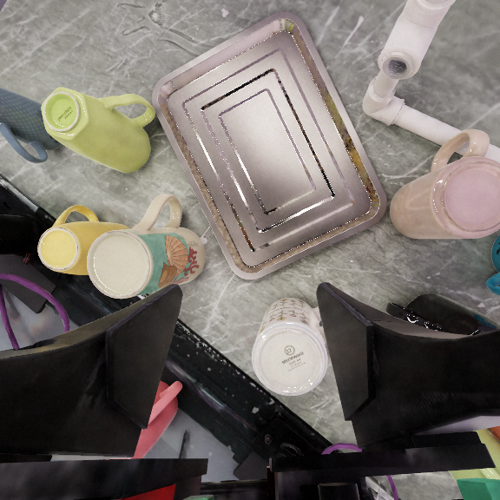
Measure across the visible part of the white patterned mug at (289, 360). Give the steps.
True size ≈ 13.1 cm
Edges: (289, 297), (289, 395)
Size in the image = 395 - 297 = 98 px
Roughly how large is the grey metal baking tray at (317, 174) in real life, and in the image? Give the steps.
True size ≈ 34.7 cm
Edges: (218, 44), (317, 251)
Size in the image = √((317 - 218)² + (251 - 44)²) = 229 px
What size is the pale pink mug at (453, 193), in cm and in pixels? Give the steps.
True size ≈ 9.3 cm
Edges: (430, 170), (493, 233)
Size in the image = √((493 - 430)² + (233 - 170)²) = 89 px
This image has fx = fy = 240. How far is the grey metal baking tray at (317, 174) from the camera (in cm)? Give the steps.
Depth = focal length × true size / size in the image = 240 × 34.7 / 229 = 36.4 cm
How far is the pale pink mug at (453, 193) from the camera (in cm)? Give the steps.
Depth = focal length × true size / size in the image = 240 × 9.3 / 89 = 25.1 cm
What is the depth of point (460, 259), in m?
0.36
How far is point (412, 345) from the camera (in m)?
0.07
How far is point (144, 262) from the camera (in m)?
0.26
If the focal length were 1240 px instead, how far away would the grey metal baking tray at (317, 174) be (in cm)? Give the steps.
Depth = focal length × true size / size in the image = 1240 × 34.7 / 229 = 187.9 cm
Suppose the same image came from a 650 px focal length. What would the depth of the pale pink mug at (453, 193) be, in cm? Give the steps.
Depth = focal length × true size / size in the image = 650 × 9.3 / 89 = 67.9 cm
